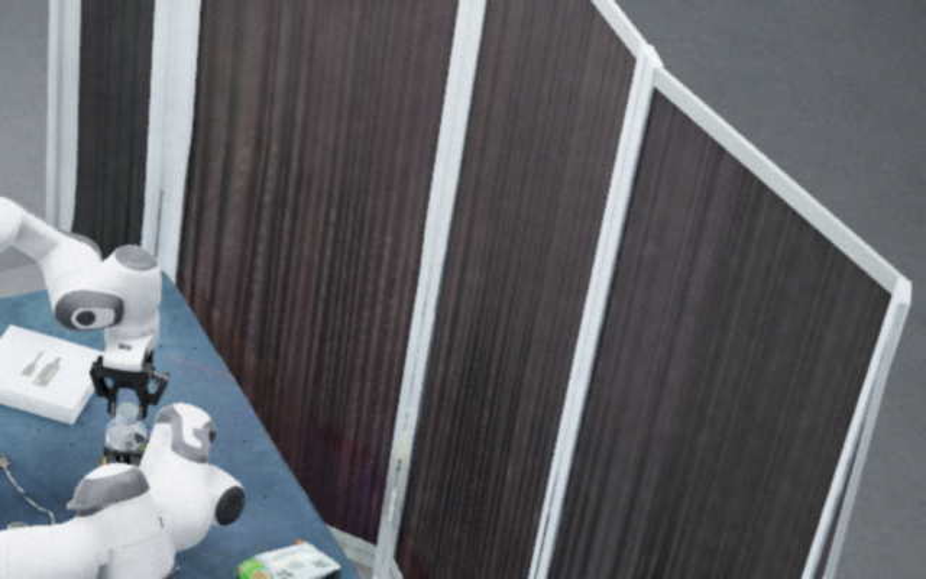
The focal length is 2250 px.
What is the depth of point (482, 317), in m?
4.148
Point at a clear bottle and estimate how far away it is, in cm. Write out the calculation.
Location: (119, 434)
Opposite edges: (105, 433), (147, 438)
Span in the image = √((147 - 105)² + (438 - 433)²) = 42 px
Physical span ≈ 7.2 cm
Depth = focal length × physical span / span in the image = 2250 × 7.2 / 42 = 385.7 cm
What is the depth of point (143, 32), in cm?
436.8
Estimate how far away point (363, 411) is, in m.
4.622
